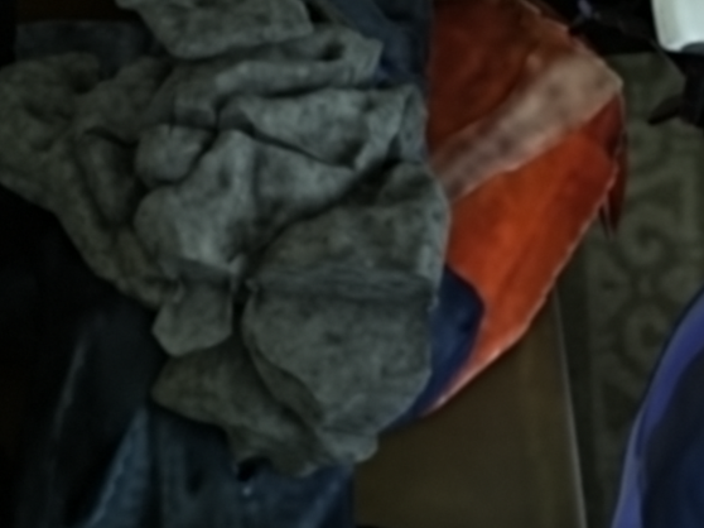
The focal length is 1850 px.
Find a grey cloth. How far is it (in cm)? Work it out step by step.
Location: (281, 118)
Edge pixels: (144, 304), (379, 54)
Size in the image = sqrt((379 - 144)^2 + (304 - 54)^2) = 343 px
Physical size: about 18.6 cm
Distance from the camera = focal length * physical size / size in the image = 1850 * 18.6 / 343 = 100.3 cm
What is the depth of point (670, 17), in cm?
96.0
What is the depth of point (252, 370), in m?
0.984
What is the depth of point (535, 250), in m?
1.292
